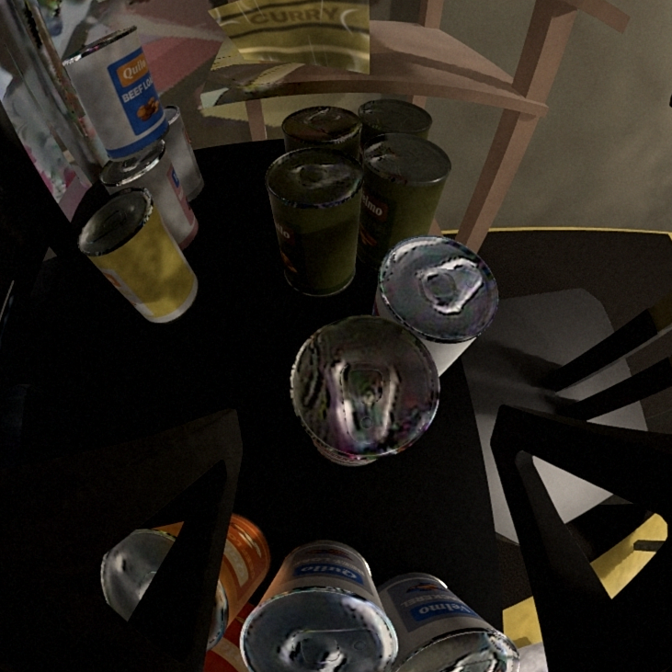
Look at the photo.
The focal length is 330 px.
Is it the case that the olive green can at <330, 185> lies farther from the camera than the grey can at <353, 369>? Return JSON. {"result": true}
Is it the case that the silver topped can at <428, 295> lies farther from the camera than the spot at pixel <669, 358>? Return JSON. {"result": false}
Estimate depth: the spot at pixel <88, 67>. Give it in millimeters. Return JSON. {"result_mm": 104}
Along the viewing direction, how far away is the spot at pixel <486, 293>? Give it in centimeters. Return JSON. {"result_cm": 13.1}
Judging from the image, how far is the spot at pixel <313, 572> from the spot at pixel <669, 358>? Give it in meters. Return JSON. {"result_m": 0.625}
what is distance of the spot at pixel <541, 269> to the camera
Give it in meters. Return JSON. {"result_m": 1.146}
